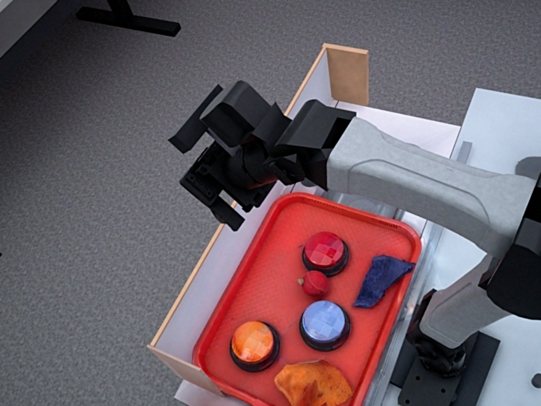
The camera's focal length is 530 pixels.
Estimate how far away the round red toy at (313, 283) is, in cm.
93.8
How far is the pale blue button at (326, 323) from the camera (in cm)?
90.7
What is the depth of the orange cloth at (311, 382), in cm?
88.1
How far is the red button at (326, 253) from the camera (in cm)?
97.9
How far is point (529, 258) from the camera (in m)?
0.444
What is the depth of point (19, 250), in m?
2.089
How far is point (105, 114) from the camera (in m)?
2.455
